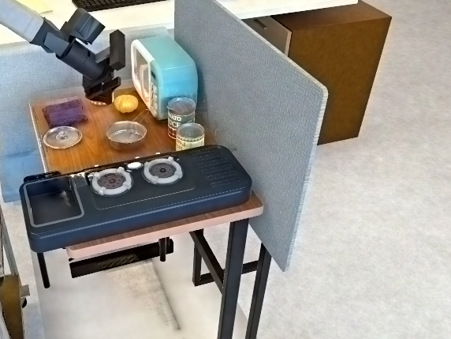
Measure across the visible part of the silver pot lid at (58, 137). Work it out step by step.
True size ~ 9.9 cm
Opposite edges: (41, 137), (81, 137)
Size in the image = 81 - 41 = 40 px
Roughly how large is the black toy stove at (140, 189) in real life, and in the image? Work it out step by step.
True size ~ 46.5 cm
Opposite edges: (23, 217), (242, 166)
Size in the image = sqrt((242 - 23)**2 + (217 - 166)**2) = 225 px
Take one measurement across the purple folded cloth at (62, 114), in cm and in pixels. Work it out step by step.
True size ~ 10.0 cm
Opposite edges: (45, 118), (82, 110)
Size in the image = sqrt((82 - 45)**2 + (118 - 110)**2) = 38 px
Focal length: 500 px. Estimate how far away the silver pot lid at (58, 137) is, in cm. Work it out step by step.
Depth = focal length * true size / size in the image = 500 * 9.9 / 40 = 123.8 cm
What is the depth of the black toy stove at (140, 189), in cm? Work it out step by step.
Depth = focal length * true size / size in the image = 500 * 46.5 / 225 = 103.3 cm
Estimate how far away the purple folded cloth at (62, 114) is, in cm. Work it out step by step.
Depth = focal length * true size / size in the image = 500 * 10.0 / 38 = 131.6 cm
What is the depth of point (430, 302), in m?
1.69
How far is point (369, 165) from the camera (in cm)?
228.9
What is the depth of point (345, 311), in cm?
166.7
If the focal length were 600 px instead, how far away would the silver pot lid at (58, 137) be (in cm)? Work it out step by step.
Depth = focal length * true size / size in the image = 600 * 9.9 / 40 = 148.5 cm
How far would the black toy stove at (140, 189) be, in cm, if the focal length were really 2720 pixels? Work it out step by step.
Depth = focal length * true size / size in the image = 2720 * 46.5 / 225 = 562.1 cm
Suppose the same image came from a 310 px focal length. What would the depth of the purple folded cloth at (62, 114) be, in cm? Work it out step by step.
Depth = focal length * true size / size in the image = 310 * 10.0 / 38 = 81.6 cm
